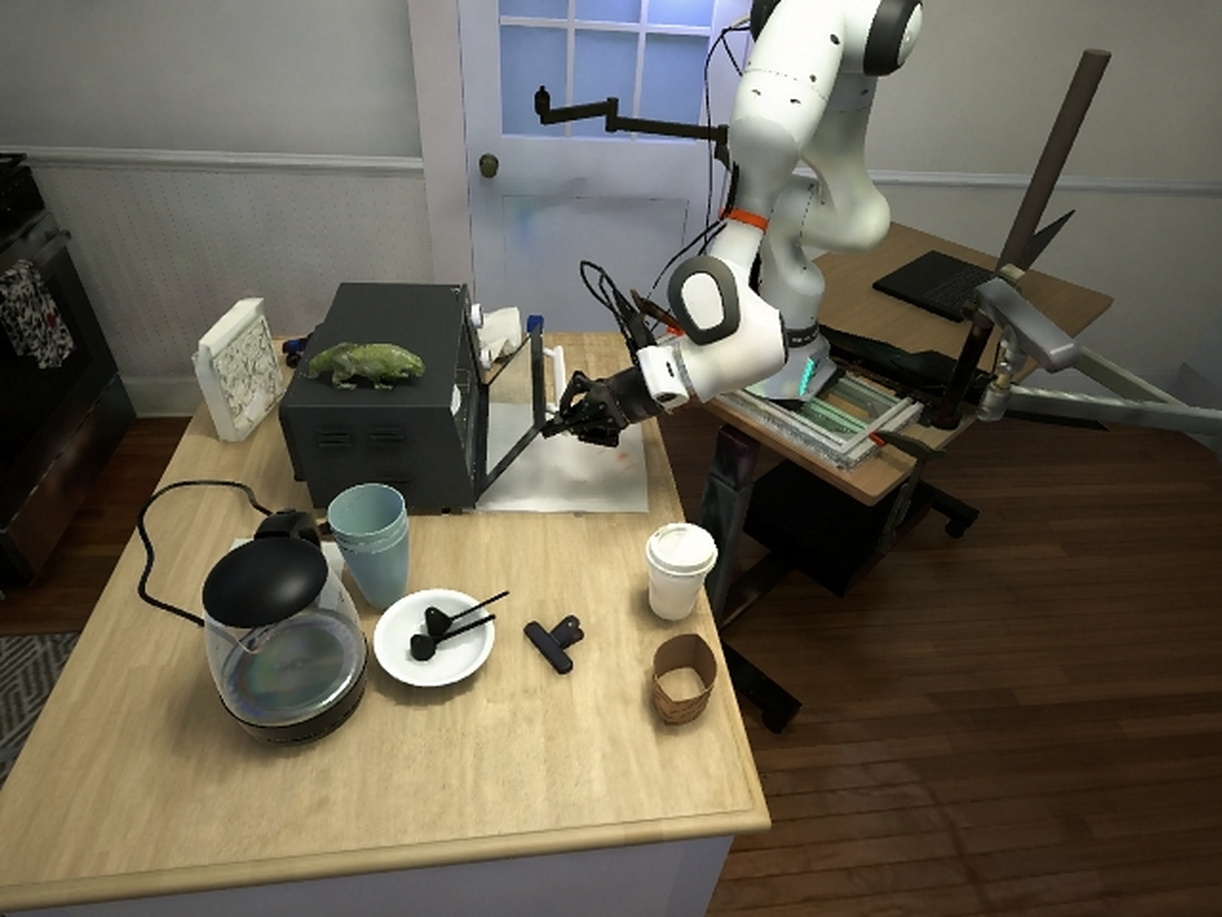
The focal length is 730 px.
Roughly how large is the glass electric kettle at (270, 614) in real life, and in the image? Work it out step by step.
True span ~ 22.3 cm
Edge pixels: (239, 546), (322, 729)
Apparent span = sqrt((322 - 239)**2 + (729 - 546)**2) = 201 px
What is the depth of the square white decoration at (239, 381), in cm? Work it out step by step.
True span ~ 19.1 cm
Edge pixels: (223, 315), (252, 429)
Apparent span = sqrt((252 - 223)**2 + (429 - 315)**2) = 118 px
Distance = focal length * true span / apparent span = 730 * 19.1 / 118 = 118.2 cm
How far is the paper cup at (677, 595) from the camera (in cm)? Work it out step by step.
True span ~ 6.2 cm
Edge pixels: (649, 591), (696, 599)
Apparent span = sqrt((696 - 649)**2 + (599 - 591)**2) = 48 px
Distance = focal length * true span / apparent span = 730 * 6.2 / 48 = 94.3 cm
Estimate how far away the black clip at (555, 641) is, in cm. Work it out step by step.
True span ~ 6.1 cm
Edge pixels: (542, 653), (580, 621)
Apparent span = sqrt((580 - 542)**2 + (653 - 621)**2) = 50 px
Distance = focal length * true span / apparent span = 730 * 6.1 / 50 = 89.1 cm
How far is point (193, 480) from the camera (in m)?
1.13
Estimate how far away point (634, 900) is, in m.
0.93
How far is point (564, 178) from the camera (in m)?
2.28
